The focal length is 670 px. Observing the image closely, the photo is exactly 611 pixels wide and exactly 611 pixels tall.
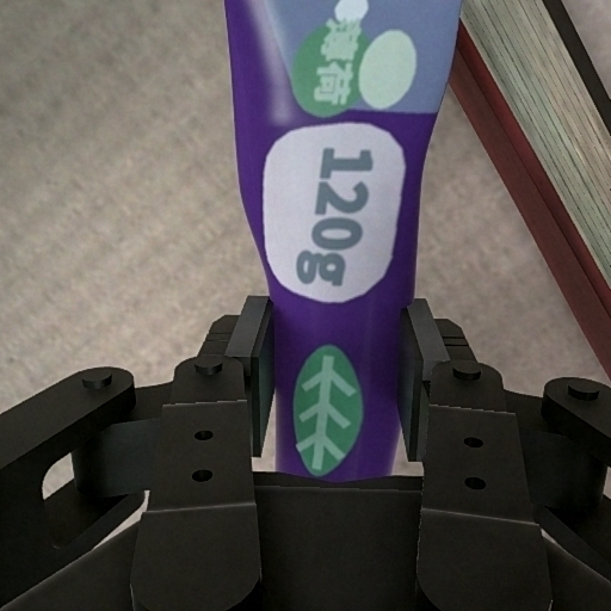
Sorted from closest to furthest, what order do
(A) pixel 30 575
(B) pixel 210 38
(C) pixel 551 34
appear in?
(A) pixel 30 575, (C) pixel 551 34, (B) pixel 210 38

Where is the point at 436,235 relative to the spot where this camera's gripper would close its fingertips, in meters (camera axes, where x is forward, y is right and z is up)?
(0.076, 0.038, 0.034)

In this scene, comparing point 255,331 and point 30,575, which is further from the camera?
point 255,331

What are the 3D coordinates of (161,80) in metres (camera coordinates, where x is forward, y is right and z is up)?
(0.218, -0.047, 0.073)

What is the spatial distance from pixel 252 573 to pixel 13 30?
21.0 cm

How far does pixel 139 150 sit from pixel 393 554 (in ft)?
0.602

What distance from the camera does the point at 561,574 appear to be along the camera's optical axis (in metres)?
0.073

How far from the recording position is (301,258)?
0.473 feet

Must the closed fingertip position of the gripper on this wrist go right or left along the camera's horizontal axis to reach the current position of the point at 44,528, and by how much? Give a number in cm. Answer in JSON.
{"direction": "left", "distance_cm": 4.6}

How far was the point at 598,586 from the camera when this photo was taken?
72 millimetres

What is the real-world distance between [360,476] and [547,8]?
140 millimetres

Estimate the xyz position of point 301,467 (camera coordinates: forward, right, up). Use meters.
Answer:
(0.153, -0.001, -0.037)

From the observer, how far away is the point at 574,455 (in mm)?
108

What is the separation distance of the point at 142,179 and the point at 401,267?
119 mm

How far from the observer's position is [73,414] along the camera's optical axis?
0.103 meters

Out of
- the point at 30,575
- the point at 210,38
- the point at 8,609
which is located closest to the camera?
the point at 8,609

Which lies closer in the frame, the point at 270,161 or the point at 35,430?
the point at 35,430

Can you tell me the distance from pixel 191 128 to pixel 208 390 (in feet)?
0.447

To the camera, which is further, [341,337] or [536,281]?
[536,281]

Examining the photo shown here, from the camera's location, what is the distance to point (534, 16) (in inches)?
7.49

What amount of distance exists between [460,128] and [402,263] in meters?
0.092

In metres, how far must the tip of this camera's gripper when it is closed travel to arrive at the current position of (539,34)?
0.112

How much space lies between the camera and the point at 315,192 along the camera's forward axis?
0.463 ft

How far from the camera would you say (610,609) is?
69 millimetres

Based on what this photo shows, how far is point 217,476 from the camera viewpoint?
3.13 inches

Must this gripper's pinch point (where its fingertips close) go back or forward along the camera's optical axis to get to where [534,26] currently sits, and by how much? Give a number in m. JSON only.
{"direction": "forward", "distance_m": 0.035}

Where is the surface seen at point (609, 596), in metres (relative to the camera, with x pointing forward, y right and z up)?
(0.070, 0.032, -0.031)
